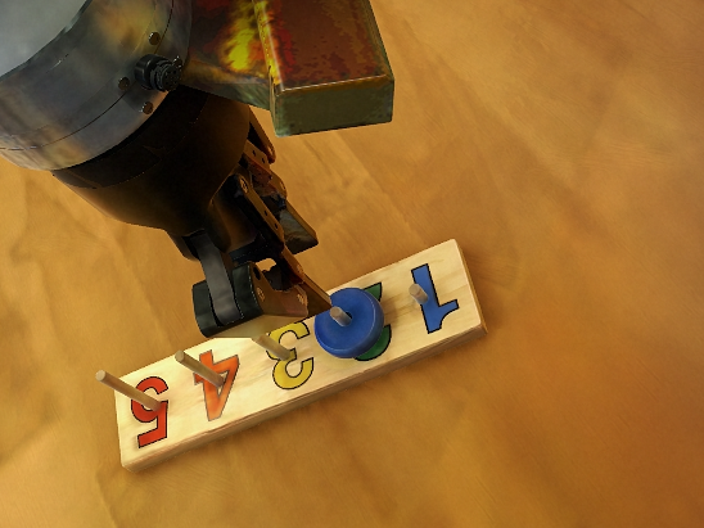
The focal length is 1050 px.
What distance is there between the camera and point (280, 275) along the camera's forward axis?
1.500 feet

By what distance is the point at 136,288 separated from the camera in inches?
25.56

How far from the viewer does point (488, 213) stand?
0.568 meters

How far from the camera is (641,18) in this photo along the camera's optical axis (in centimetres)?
58.1

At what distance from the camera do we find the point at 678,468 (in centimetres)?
47.2

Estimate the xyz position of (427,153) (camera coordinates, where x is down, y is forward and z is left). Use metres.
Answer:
(-0.063, 0.602, -0.043)

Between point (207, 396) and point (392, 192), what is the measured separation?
6.09 inches

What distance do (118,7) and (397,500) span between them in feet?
0.971

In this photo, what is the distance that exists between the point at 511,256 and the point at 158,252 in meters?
0.228

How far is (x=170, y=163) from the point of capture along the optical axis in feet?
1.205

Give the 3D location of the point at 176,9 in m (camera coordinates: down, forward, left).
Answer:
(-0.083, 0.343, 0.057)

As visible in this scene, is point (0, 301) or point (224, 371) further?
point (0, 301)

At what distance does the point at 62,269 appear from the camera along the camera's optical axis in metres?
0.683

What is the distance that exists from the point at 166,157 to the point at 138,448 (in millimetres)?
265

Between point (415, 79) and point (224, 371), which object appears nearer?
point (224, 371)

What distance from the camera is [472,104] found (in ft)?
1.980

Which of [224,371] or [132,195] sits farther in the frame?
[224,371]
